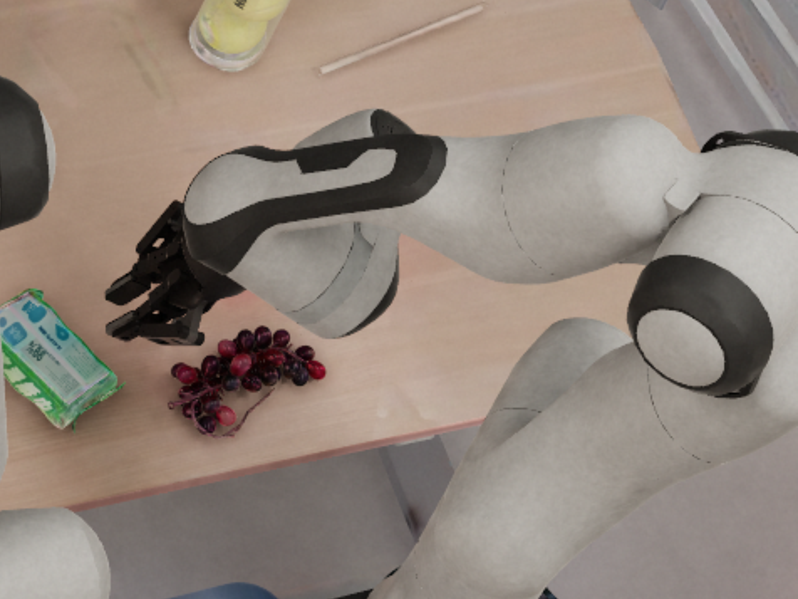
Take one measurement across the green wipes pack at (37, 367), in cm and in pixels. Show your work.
Physical span ≈ 7.3 cm
Opposite edges: (14, 389), (75, 333)
Apparent span = sqrt((75 - 14)^2 + (389 - 333)^2) = 83 px
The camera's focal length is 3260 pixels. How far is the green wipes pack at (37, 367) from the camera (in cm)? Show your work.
Depth = focal length * physical span / apparent span = 3260 * 7.3 / 83 = 286.7 cm
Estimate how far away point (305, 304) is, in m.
2.509
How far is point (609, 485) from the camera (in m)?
2.428
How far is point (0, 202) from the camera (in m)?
2.257
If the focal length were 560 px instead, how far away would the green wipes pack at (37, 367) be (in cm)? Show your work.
Depth = focal length * physical span / apparent span = 560 * 7.3 / 83 = 49.3 cm
